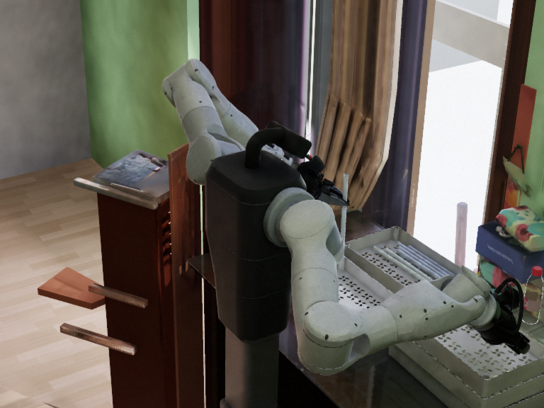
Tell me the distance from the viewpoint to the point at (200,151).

~2.32 m

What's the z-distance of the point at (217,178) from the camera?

~2.17 m

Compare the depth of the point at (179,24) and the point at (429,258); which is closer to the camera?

The point at (429,258)

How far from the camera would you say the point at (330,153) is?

~2.94 m

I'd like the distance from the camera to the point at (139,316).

~3.07 m

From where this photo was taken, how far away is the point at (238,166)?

~2.17 m

